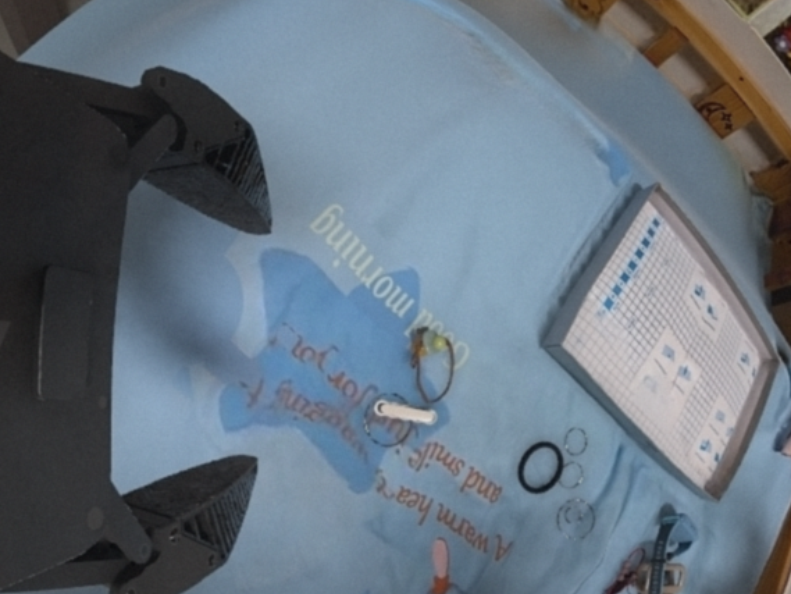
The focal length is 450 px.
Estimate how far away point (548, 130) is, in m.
0.413
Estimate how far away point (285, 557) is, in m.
0.318
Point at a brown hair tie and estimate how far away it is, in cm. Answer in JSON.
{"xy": [428, 340], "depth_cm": 37.4}
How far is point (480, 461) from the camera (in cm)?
41.8
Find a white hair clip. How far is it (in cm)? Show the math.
Location: (413, 411)
Edge pixels: (374, 406), (436, 418)
Size in the image = √((436 - 374)² + (418 - 406)²) = 63 px
Physical size ≈ 5.4 cm
Depth = focal length × physical size / size in the image = 450 × 5.4 / 63 = 38.6 cm
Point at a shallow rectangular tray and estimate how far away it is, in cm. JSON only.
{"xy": [684, 394], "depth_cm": 51.0}
